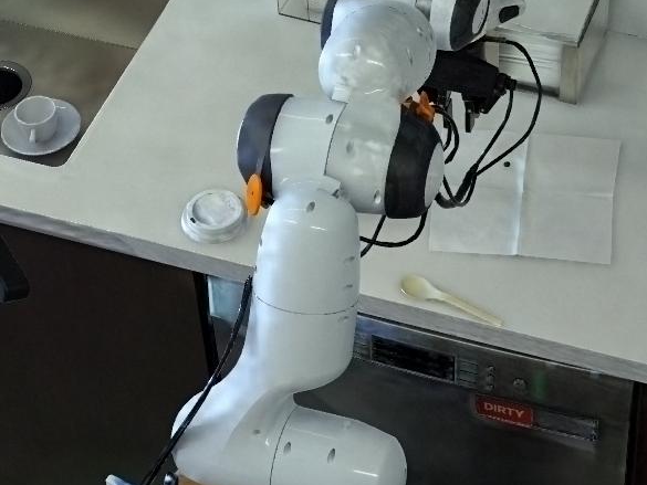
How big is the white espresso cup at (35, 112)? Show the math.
Physical size ≈ 7.0 cm
Edges: (28, 97), (48, 138)
Size in the image = √((48 - 28)² + (138 - 97)²) = 46 px
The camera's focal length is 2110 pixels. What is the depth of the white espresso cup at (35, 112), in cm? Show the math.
Distance from the camera = focal length · physical size / size in the image = 2110 · 7.0 / 46 = 321.1 cm
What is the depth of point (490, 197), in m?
2.852
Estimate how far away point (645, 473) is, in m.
2.839
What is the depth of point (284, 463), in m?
2.187
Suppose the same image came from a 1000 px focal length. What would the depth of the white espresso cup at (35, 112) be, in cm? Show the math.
Distance from the camera = focal length · physical size / size in the image = 1000 · 7.0 / 46 = 152.2 cm
